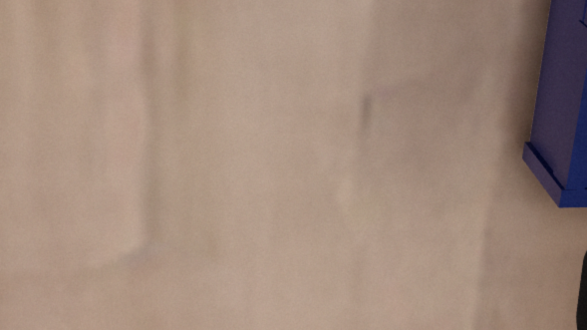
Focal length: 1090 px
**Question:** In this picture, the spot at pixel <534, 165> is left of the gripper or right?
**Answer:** right

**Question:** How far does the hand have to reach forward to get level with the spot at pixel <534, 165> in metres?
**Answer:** 0.031

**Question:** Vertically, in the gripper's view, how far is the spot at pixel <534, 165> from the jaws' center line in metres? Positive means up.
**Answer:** 0.002

